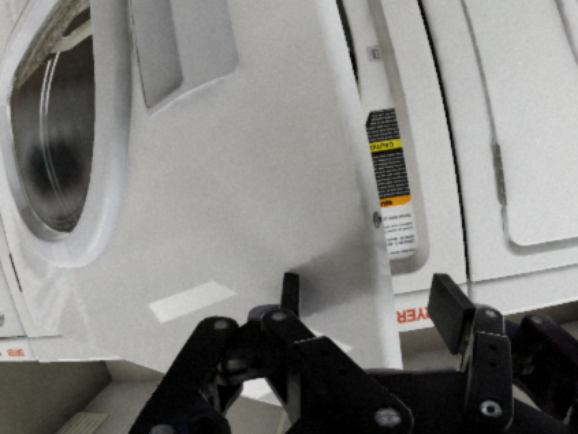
The estimated depth of point [226, 275] from the camera is 18.3 cm.
As for point [349, 174] and point [194, 184], the farther away is point [194, 184].
Of point [574, 284] and point [245, 42], nearest the camera position is point [245, 42].
Going straight from point [194, 184] to point [245, 42] covers 7.3 cm.
Point [278, 199] sits 15.5 cm from the camera.
